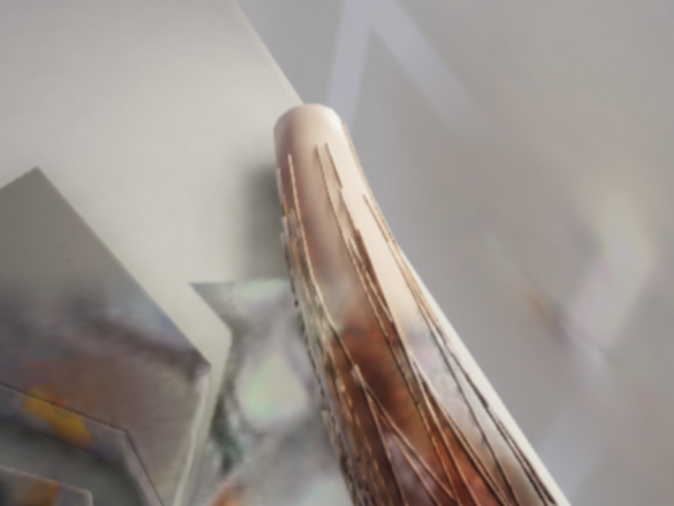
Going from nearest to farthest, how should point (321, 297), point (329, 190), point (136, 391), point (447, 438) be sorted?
point (447, 438) → point (136, 391) → point (321, 297) → point (329, 190)

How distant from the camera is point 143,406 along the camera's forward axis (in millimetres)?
334

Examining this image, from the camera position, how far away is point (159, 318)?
0.356 metres

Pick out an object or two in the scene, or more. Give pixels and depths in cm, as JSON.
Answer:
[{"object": "grey angular block", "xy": [12, 286], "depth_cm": 35.4}]

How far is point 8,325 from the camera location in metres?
0.345

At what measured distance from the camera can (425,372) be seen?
1.091 feet

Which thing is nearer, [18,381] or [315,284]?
[18,381]

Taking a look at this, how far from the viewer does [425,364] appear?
33.5 cm

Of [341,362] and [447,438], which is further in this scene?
[341,362]

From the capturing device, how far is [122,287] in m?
0.361

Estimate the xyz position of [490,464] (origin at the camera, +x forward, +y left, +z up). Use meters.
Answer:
(0.311, -0.045, -0.062)

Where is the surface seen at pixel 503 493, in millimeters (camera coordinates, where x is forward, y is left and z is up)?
(303, -47, -69)

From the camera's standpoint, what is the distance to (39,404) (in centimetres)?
33.0

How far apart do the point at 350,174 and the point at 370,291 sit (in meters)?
0.062

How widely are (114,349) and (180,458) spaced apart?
0.044 metres

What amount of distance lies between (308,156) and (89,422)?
0.430 ft

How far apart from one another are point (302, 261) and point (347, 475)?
0.078 meters

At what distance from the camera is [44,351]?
1.118 ft
